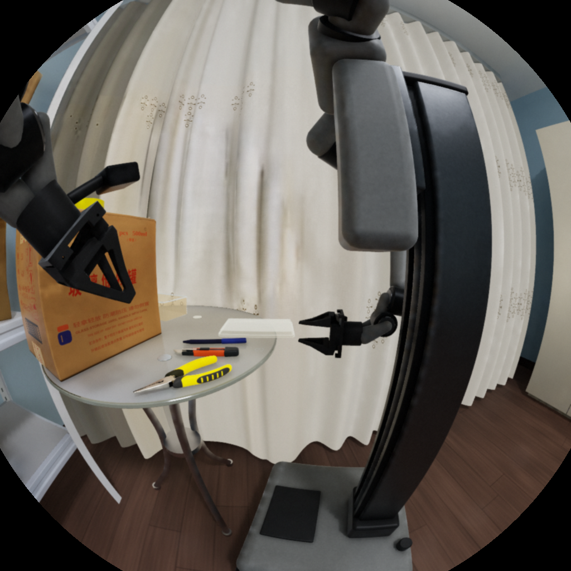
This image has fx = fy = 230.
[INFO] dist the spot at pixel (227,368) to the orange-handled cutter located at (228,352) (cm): 6.3
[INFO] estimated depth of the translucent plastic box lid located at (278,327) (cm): 52.3
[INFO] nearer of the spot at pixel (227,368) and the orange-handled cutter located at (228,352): spot at pixel (227,368)
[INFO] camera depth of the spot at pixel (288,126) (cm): 59.4
